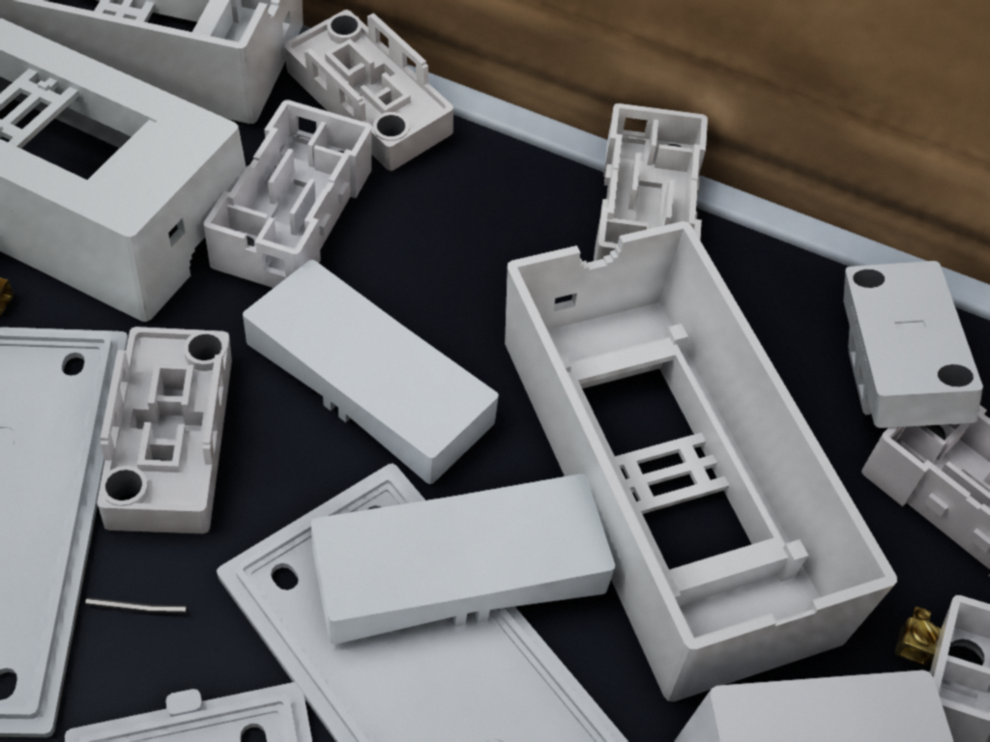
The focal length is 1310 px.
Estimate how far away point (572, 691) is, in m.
0.206
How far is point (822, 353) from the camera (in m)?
0.255
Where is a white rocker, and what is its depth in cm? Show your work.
Position in the image: (364, 564)
Endpoints: (319, 583), (605, 535)
Span in the image = √((605 − 319)² + (583 − 535)²) = 290 px
True span ≈ 4.7 cm
Distance from the camera = focal length × true span ÷ span in the image = 1310 × 4.7 ÷ 290 = 21.2 cm
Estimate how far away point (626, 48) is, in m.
0.273
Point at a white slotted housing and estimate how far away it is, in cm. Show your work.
Position in the image: (123, 198)
Endpoints: (43, 272), (130, 76)
Span in the image = √((130 − 43)² + (272 − 76)²) = 214 px
True span ≈ 4.1 cm
Distance from the camera = focal length × true span ÷ span in the image = 1310 × 4.1 ÷ 214 = 25.1 cm
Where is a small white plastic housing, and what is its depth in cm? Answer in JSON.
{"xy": [348, 76], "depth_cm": 27.8}
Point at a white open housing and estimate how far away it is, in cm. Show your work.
Position in the image: (666, 328)
Endpoints: (608, 255), (791, 662)
Span in the image = √((791 − 608)² + (662 − 255)²) = 446 px
True span ≈ 8.0 cm
Distance from the camera = focal length × true span ÷ span in the image = 1310 × 8.0 ÷ 446 = 23.5 cm
